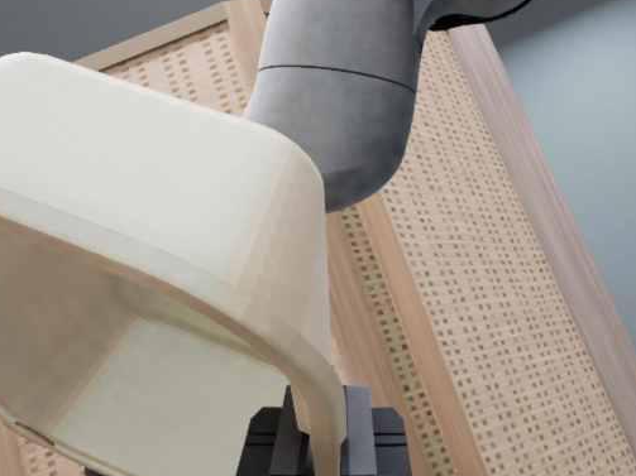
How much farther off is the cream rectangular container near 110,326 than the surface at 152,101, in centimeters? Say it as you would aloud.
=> Twelve centimetres.
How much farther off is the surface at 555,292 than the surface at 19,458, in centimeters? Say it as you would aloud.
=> Nineteen centimetres.
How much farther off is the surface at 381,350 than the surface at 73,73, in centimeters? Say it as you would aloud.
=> Ninety-two centimetres.
